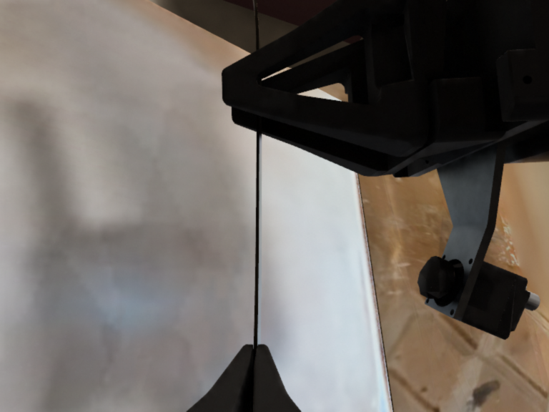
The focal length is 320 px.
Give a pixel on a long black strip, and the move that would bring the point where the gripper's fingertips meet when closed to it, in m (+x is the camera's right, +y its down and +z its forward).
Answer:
(257, 272), offset (0.000, -0.029, 0.004)

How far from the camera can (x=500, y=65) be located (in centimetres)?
9.2

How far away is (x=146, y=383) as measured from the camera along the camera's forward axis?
192 millimetres

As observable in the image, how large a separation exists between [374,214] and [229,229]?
0.790 feet

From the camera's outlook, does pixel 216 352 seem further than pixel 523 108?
Yes

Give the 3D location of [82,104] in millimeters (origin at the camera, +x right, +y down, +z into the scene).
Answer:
(-139, -74, 228)

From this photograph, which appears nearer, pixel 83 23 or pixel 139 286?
pixel 139 286

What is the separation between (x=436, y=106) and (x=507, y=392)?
0.45 m

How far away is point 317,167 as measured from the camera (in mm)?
357

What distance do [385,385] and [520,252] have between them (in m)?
0.36

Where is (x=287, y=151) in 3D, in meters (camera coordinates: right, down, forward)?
(0.013, -0.058, 0.336)

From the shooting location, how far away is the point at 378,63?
0.12 m

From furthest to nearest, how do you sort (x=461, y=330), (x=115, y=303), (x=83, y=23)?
1. (x=461, y=330)
2. (x=83, y=23)
3. (x=115, y=303)

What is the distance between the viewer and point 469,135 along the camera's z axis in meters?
0.10

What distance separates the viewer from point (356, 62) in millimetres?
156

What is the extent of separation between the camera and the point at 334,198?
1.162 feet

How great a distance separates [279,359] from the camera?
0.25 m

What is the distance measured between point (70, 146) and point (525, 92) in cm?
24.3
